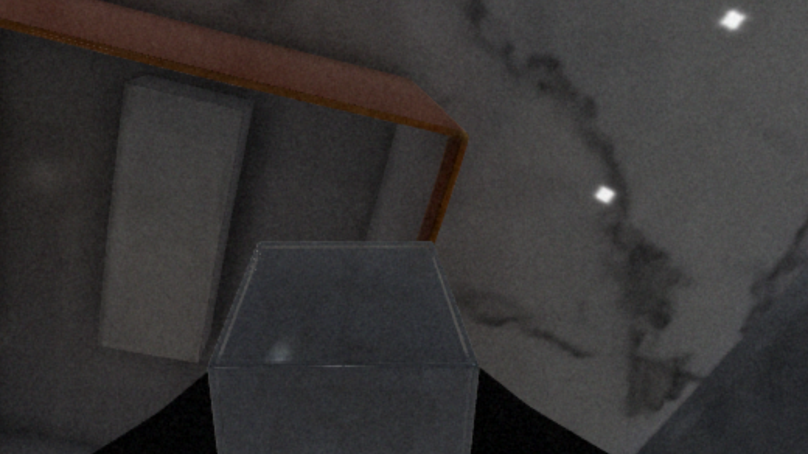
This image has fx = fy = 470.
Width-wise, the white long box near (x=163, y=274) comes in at 5.7 centimeters.
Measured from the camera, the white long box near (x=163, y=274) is 24.1 centimeters away.
